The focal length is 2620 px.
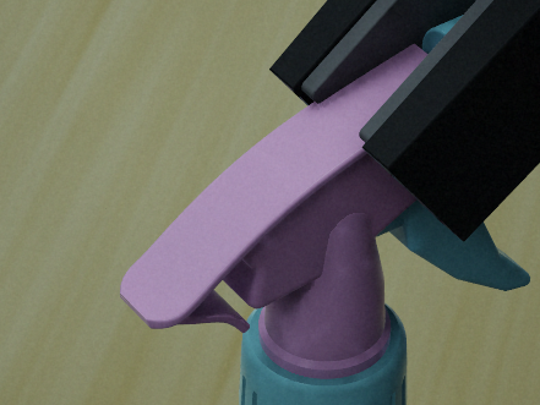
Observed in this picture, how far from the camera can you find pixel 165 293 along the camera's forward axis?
403mm

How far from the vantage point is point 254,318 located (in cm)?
43.9

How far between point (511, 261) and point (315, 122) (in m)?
0.058

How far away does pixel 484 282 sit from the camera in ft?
1.468

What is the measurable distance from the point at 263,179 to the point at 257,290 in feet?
0.059

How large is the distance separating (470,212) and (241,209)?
3.8 centimetres

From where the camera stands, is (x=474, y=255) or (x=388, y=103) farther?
(x=474, y=255)

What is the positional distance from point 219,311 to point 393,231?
3.9 cm

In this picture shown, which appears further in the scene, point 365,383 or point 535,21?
point 365,383

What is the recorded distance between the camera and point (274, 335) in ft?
1.408

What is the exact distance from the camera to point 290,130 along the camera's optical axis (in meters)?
0.410

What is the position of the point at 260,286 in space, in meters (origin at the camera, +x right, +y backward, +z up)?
(-0.002, -0.410, -0.013)

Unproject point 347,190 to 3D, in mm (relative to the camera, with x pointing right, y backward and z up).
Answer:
(12, -409, 2)

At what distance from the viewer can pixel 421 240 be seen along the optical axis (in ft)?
1.412

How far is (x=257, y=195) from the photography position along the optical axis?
0.405 m

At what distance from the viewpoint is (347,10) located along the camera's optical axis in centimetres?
41.3

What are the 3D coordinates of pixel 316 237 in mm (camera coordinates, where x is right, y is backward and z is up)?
(7, -411, -6)

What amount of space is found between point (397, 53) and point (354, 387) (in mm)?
55

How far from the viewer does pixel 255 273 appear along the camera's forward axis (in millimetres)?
408

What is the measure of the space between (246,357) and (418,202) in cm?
3.9

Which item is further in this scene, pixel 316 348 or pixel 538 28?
pixel 316 348
